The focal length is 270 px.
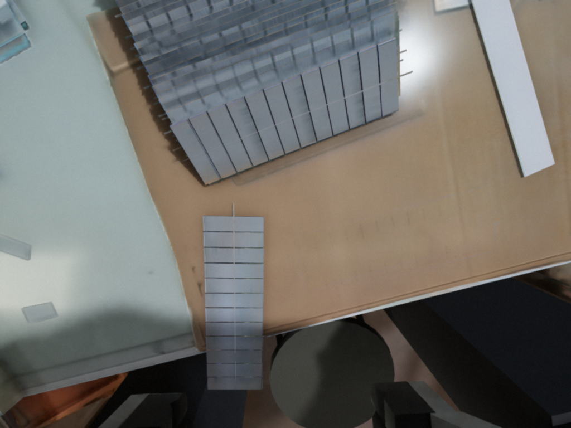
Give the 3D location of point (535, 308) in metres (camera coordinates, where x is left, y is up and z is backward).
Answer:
(-0.309, -0.117, -0.328)

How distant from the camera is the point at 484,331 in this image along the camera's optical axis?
31.3 centimetres

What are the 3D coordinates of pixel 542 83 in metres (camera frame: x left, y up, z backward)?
(-0.162, 0.082, -0.167)

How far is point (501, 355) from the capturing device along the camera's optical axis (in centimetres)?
27.6

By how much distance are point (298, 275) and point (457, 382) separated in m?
0.335

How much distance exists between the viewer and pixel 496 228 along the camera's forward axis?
181mm

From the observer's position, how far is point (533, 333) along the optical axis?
0.293 m

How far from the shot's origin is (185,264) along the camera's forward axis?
0.180m

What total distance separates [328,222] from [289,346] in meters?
0.483

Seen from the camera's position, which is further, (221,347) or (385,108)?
(221,347)

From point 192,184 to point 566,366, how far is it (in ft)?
1.205

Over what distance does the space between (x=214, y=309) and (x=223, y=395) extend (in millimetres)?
288

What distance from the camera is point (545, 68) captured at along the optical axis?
0.166 meters

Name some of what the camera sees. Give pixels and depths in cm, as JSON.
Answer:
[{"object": "white strip", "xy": [517, 101], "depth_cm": 16.6}]

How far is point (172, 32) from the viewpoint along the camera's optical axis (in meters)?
0.134

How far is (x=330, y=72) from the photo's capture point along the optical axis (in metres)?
0.142

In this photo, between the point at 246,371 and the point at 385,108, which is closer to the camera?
the point at 385,108
